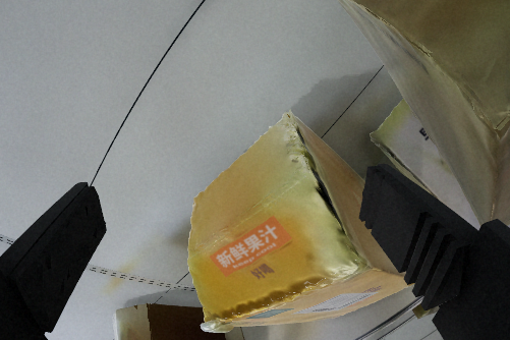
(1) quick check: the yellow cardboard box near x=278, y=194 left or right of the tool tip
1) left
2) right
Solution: 2)
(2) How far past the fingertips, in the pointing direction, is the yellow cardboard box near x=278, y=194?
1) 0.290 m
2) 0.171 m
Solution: 2)
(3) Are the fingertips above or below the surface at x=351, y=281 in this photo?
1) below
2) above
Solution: 2)
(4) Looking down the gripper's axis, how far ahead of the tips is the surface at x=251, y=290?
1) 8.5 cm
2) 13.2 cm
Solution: 2)
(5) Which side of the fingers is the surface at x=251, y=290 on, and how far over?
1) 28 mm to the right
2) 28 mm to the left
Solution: 1)
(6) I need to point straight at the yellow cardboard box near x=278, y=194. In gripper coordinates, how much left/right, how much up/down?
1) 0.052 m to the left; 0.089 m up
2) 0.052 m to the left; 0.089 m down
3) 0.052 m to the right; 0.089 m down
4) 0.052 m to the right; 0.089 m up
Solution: 3)
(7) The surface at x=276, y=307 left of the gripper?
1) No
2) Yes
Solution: 1)
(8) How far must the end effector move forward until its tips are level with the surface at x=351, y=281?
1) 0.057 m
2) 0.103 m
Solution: 2)
